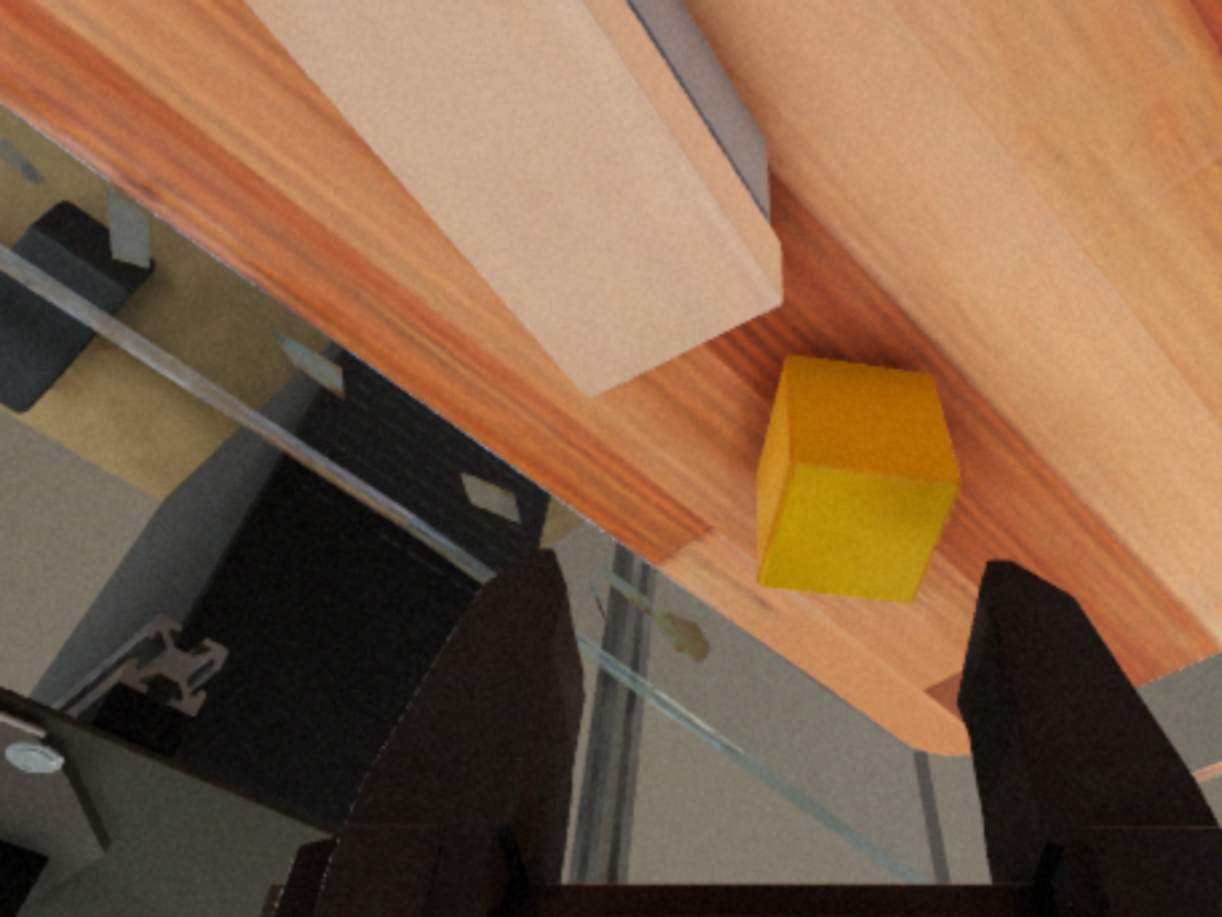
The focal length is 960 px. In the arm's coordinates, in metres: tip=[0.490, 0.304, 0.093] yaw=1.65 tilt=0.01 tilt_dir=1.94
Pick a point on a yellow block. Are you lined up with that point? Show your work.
Yellow block: pixel (886, 445)
Spot straight below the gripper: (765, 364)
Gap right in the picture ≈ 0.019 m
Gap up in the picture ≈ -0.001 m
Picture right, in the arm's axes = (cos(yaw), sin(yaw)) = (cos(1.65), sin(1.65)) = (-0.079, 0.997)
Picture up, in the arm's axes = (-sin(yaw), cos(yaw)) = (-0.997, -0.079)
Move = gap right × picture right + gap up × picture up = 0.019 × (-0.079, 0.997) + (-0.001) × (-0.997, -0.079) = (-0.001, 0.019) m
Goal = tip + move = (0.490, 0.304) + (-0.001, 0.019) = (0.489, 0.323) m
Length of the move = √((-0.001)² + 0.019²) = 0.019 m
Lined up (within 0.02 m)? 0.019 < 0.02, so yes
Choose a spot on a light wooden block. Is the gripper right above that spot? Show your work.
Light wooden block: pixel (538, 188)
Spot straight below the gripper: (765, 364)
Gap right in the picture ≈ -0.027 m
Gap up in the picture ≈ 0.056 m
Picture right, in the arm's axes = (cos(yaw), sin(yaw)) = (cos(1.65), sin(1.65)) = (-0.079, 0.997)
Picture up, in the arm's axes = (-sin(yaw), cos(yaw)) = (-0.997, -0.079)
Move = gap right × picture right + gap up × picture up = -0.027 × (-0.079, 0.997) + 0.056 × (-0.997, -0.079) = (-0.054, -0.031) m
Goal = tip + move = (0.490, 0.304) + (-0.054, -0.031) = (0.436, 0.273) m
Length of the move = √((-0.054)² + (-0.031)²) = 0.062 m
Lined up (within 0.02 m)? 0.062 ≥ 0.02, so no
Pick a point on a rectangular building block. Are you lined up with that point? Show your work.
Rectangular building block: pixel (696, 76)
Spot straight below the gripper: (765, 364)
Gap right in the picture ≈ -0.010 m
Gap up in the picture ≈ 0.060 m
Picture right, in the arm's axes = (cos(yaw), sin(yaw)) = (cos(1.65), sin(1.65)) = (-0.079, 0.997)
Picture up, in the arm's axes = (-sin(yaw), cos(yaw)) = (-0.997, -0.079)
Move = gap right × picture right + gap up × picture up = -0.010 × (-0.079, 0.997) + 0.060 × (-0.997, -0.079) = (-0.059, -0.015) m
Goal = tip + move = (0.490, 0.304) + (-0.059, -0.015) = (0.431, 0.289) m
Length of the move = √((-0.059)² + (-0.015)²) = 0.061 m
Lined up (within 0.02 m)? 0.061 ≥ 0.02, so no
